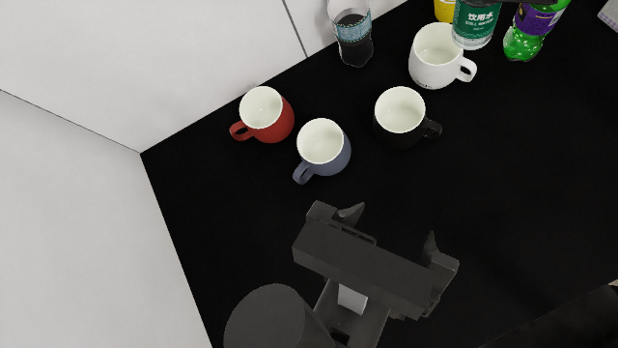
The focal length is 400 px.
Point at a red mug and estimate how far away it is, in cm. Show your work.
Position in the image: (260, 114)
Endpoints: (239, 112), (294, 116)
Span in the image = √((294 − 239)² + (116 − 112)²) = 55 px
Actual span ≈ 10.2 cm
Distance from the camera = focal length × actual span / span in the image = 400 × 10.2 / 55 = 74.2 cm
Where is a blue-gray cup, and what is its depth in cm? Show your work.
Position in the image: (324, 136)
Endpoints: (320, 175), (326, 119)
Span in the image = √((326 − 320)² + (175 − 119)²) = 56 px
Actual span ≈ 10.2 cm
Distance from the camera = focal length × actual span / span in the image = 400 × 10.2 / 56 = 72.9 cm
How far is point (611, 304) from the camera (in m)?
1.09
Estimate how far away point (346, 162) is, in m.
0.72
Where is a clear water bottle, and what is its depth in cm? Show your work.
Position in the image: (474, 21)
Endpoints: (452, 22), (494, 27)
Span in the image = √((494 − 452)² + (27 − 22)²) = 42 px
Actual span ≈ 5.6 cm
Distance from the camera = focal length × actual span / span in the image = 400 × 5.6 / 42 = 53.3 cm
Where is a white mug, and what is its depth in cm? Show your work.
Position in the image: (435, 55)
Endpoints: (418, 31), (450, 82)
Span in the image = √((450 − 418)² + (82 − 31)²) = 60 px
Actual span ≈ 11.1 cm
Distance from the camera = focal length × actual span / span in the image = 400 × 11.1 / 60 = 74.0 cm
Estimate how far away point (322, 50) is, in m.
0.82
